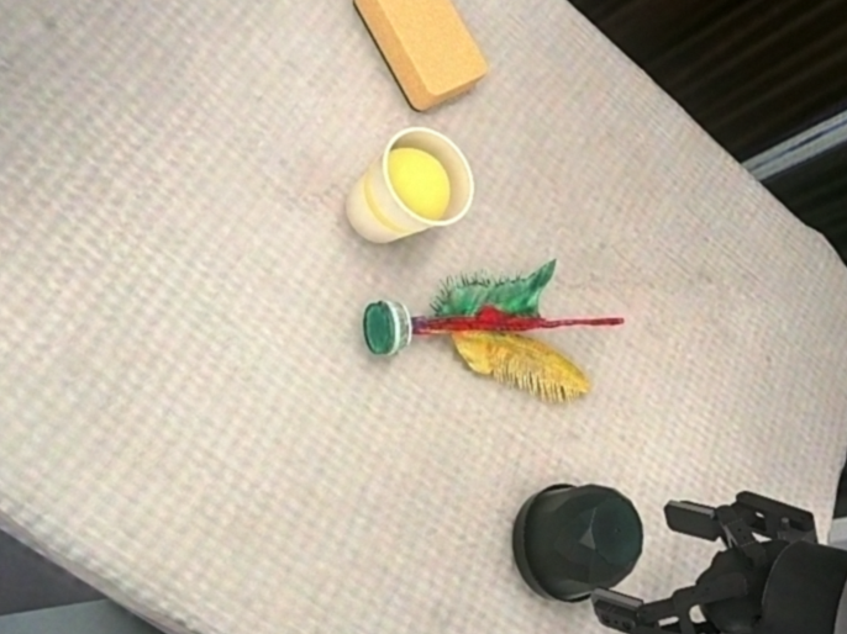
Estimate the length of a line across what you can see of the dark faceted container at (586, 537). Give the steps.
Actual span ≈ 8.3 cm
Edges: (526, 553), (641, 524)
Span in the image = sqrt((641 - 526)^2 + (553 - 524)^2) = 119 px
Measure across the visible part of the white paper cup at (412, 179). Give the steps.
Actual span ≈ 7.2 cm
Edges: (370, 188), (470, 168)
Span in the image = sqrt((470 - 370)^2 + (188 - 168)^2) = 102 px
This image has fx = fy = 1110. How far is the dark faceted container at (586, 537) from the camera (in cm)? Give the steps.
Depth = focal length * actual span / span in the image = 1110 * 8.3 / 119 = 77.4 cm
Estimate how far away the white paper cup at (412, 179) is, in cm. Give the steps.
Depth = focal length * actual span / span in the image = 1110 * 7.2 / 102 = 78.4 cm
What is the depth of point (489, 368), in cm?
82.2
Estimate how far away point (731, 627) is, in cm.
65.7
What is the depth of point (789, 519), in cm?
72.9
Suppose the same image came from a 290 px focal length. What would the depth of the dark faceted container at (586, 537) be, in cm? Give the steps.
Depth = focal length * actual span / span in the image = 290 * 8.3 / 119 = 20.2 cm
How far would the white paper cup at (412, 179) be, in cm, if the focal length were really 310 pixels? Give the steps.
Depth = focal length * actual span / span in the image = 310 * 7.2 / 102 = 21.9 cm
